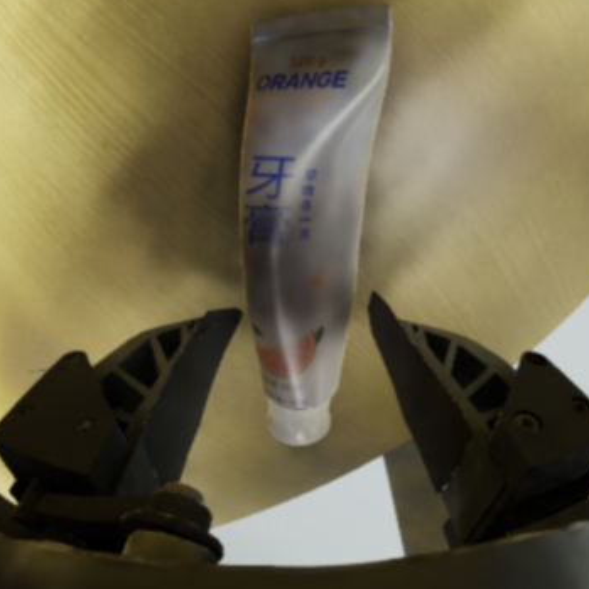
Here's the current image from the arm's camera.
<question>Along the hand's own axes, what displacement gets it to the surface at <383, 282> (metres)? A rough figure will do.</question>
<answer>Right: 0.04 m, up: 0.01 m and forward: 0.01 m</answer>
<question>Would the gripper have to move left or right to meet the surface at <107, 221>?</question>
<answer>Left</answer>
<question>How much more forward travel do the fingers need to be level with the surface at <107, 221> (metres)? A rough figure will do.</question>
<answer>About 0.01 m</answer>
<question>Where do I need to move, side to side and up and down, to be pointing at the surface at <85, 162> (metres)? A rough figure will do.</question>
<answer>Left: 0.09 m and up: 0.06 m</answer>
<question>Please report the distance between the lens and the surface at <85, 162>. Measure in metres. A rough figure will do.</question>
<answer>About 0.11 m</answer>
